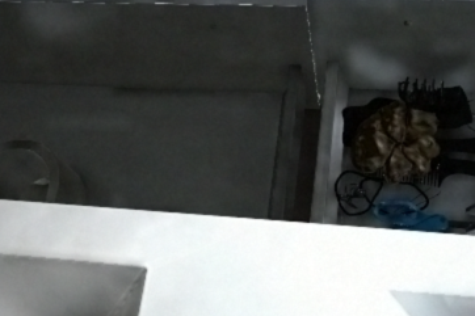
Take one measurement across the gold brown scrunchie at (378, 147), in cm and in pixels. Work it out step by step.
Real size ≈ 9.9 cm
Edges: (358, 126), (431, 157)
Apparent size = √((431 - 358)² + (157 - 126)²) = 79 px
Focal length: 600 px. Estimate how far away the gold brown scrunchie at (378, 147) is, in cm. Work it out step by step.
Distance from the camera = focal length · real size / apparent size = 600 · 9.9 / 79 = 75.2 cm
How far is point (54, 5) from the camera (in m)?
0.717
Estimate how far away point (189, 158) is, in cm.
84.0
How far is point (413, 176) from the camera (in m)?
0.750
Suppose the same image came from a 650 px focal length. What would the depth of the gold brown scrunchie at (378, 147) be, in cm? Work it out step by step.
Distance from the camera = focal length · real size / apparent size = 650 · 9.9 / 79 = 81.5 cm
